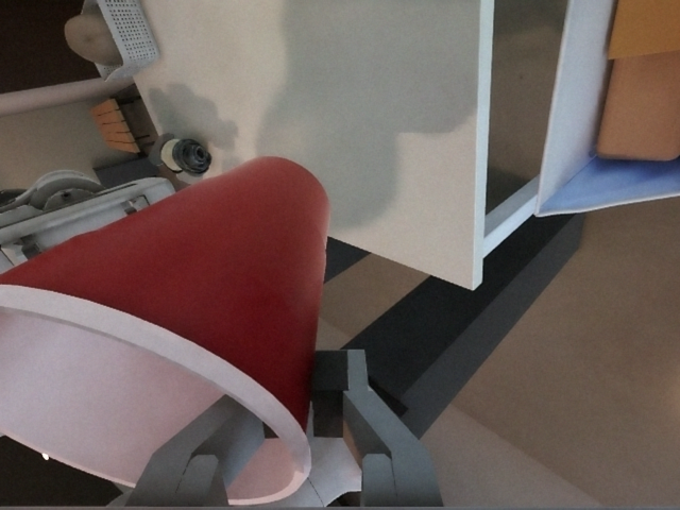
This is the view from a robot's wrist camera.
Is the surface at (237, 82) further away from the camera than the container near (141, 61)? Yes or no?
no
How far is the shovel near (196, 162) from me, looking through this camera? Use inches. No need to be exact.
22 inches.
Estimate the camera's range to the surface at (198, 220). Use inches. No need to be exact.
The surface at (198, 220) sits about 3 inches away.
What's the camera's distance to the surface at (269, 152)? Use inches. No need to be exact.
About 16 inches from the camera.
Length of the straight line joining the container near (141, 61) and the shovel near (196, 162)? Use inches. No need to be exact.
They're about 7 inches apart.
